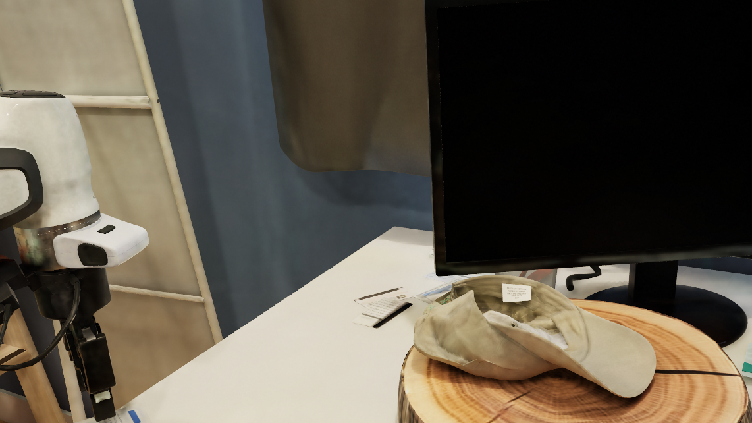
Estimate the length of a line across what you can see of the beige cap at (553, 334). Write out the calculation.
Actual size: about 23.2 cm
Edges: (422, 315), (653, 349)
Size in the image = sqrt((653 - 422)^2 + (349 - 315)^2) = 233 px
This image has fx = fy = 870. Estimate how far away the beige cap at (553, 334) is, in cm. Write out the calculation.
Distance from the camera = focal length * actual size / size in the image = 870 * 23.2 / 233 = 86.6 cm
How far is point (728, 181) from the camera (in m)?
1.022
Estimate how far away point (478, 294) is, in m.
0.999
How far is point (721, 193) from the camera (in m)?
1.027
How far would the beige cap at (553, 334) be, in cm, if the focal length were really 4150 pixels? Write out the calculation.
Distance from the camera = focal length * actual size / size in the image = 4150 * 23.2 / 233 = 413.2 cm
